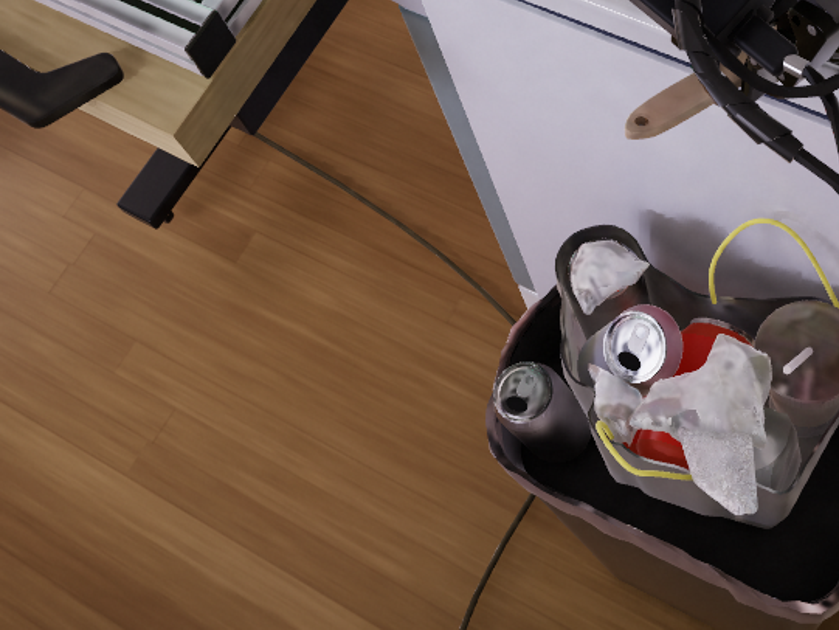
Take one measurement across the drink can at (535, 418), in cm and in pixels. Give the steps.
Actual span ~ 6.3 cm
Edges: (517, 437), (567, 387)
Apparent span = sqrt((567 - 517)**2 + (437 - 387)**2) = 71 px
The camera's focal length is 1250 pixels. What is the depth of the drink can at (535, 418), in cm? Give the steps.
Distance = focal length * actual span / apparent span = 1250 * 6.3 / 71 = 110.9 cm
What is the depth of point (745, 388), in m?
0.904
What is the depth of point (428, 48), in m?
1.046
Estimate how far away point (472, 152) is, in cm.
120.4
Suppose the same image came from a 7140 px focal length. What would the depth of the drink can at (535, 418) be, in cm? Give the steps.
Distance = focal length * actual span / apparent span = 7140 * 6.3 / 71 = 633.5 cm
